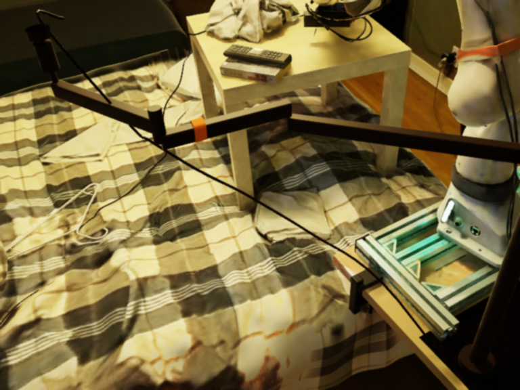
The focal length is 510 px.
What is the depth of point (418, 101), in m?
3.259
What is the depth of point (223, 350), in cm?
129.7
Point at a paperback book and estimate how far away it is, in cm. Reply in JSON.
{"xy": [260, 76], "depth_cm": 134.8}
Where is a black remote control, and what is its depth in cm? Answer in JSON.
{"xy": [283, 62], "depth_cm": 133.3}
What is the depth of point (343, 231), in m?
1.451
